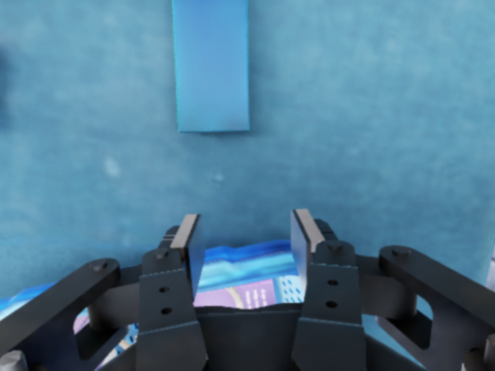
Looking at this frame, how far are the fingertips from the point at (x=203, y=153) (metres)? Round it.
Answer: 0.16
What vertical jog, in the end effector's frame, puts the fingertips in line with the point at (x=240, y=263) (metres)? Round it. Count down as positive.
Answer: 0.04
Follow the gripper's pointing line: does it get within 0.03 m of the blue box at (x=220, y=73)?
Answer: Nope.
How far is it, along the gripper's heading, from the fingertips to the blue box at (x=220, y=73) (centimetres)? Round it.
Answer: 12
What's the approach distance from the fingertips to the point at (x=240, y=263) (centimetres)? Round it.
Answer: 5
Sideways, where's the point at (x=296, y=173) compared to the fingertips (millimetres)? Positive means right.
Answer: 45
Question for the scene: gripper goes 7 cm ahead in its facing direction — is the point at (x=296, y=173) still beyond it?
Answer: Yep.
